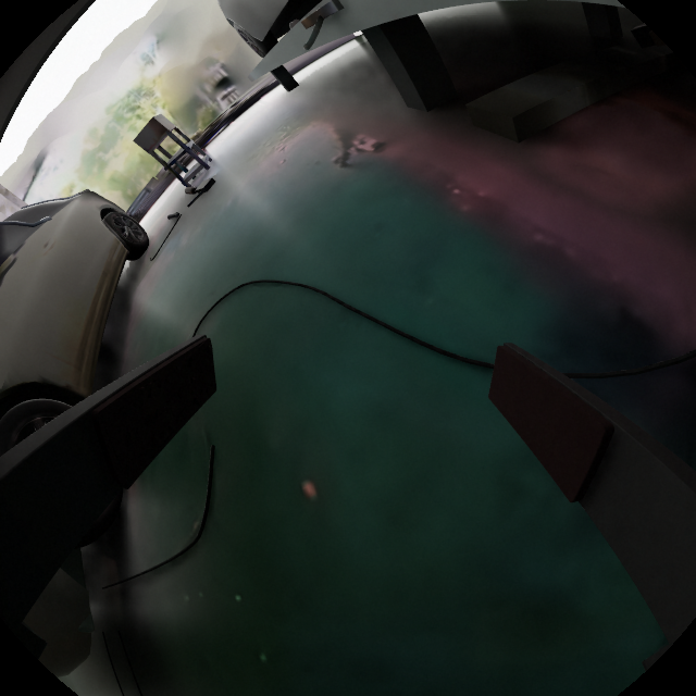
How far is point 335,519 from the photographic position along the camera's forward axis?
460mm

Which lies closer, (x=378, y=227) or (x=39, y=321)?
(x=378, y=227)

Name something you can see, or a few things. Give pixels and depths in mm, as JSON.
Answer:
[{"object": "black power cord", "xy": [489, 365], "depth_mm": 422}]

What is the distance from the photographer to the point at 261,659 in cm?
37.5

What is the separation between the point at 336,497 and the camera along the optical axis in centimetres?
47.7

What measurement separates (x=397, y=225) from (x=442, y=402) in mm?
437

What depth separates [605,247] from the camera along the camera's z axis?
0.383 meters

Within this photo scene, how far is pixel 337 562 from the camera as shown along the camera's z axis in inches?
16.55

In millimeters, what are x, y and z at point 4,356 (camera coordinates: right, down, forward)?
(-1422, 34, 667)

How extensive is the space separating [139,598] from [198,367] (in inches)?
49.44

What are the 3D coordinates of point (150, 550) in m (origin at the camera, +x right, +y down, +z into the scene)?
(-0.647, 0.665, 0.686)

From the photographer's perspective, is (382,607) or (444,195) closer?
(382,607)

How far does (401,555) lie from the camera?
1.243 ft

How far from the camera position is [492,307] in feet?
1.544

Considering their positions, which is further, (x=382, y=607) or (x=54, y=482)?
(x=382, y=607)

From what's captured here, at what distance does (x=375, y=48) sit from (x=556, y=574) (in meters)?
1.479

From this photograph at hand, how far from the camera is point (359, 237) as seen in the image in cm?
72.7

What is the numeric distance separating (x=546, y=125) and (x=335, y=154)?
79.3 cm
